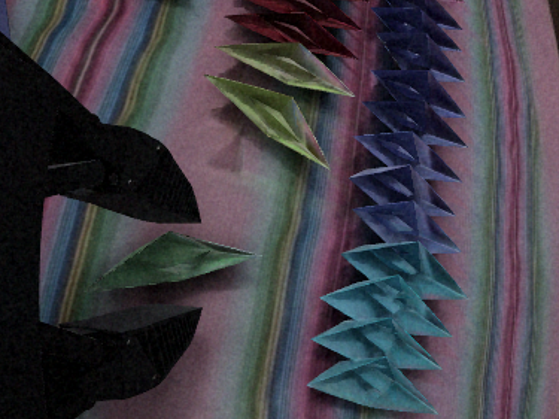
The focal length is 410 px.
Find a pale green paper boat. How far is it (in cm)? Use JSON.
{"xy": [278, 60], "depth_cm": 23.5}
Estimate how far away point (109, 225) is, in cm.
18.8
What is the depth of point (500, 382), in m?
0.297
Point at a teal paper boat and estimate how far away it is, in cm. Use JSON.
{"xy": [370, 294], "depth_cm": 24.2}
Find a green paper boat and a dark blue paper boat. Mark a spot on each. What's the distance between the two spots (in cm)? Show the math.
Green paper boat: pixel (181, 249), depth ≈ 19.7 cm
Dark blue paper boat: pixel (425, 155), depth ≈ 27.5 cm
Offset in the image plane ≈ 15.2 cm
Depth offset = 27.5 − 19.7 = 7.8 cm
Distance = √(offset in the image plane² + depth offset²) = √(15.2² + 7.8²) = 17.1 cm
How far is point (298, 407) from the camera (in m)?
0.221
